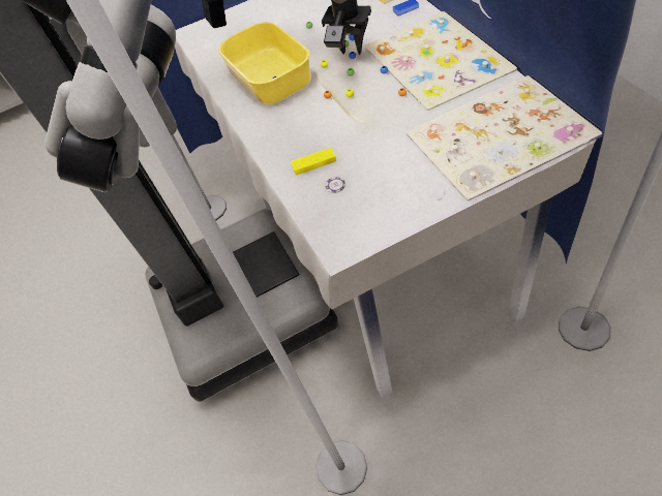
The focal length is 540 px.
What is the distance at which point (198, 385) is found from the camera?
1550mm

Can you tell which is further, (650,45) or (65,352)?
(650,45)

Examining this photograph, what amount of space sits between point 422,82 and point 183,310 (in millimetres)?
884

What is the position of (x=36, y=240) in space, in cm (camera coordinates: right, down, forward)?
(-120.7, -3.2, 218.8)

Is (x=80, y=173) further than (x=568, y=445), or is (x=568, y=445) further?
(x=568, y=445)

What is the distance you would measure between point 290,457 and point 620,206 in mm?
1334

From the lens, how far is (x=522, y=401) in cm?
148.6

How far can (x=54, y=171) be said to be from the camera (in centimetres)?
244.0

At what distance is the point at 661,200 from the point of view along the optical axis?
1.80 m

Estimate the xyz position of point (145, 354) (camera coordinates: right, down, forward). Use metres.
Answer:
(-0.615, 0.355, 1.774)

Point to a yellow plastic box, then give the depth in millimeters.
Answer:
[256, 64], 1358 millimeters

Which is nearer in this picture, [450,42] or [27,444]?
[450,42]

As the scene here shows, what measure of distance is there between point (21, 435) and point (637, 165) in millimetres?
2233

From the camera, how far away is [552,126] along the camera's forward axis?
1.05 metres

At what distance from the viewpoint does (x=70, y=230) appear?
218.7 cm

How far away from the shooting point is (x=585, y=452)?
1385mm

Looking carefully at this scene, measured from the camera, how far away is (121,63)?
44.7cm

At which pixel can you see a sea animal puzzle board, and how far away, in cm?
[445, 81], 118.9 cm

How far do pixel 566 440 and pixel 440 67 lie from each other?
3.264 ft
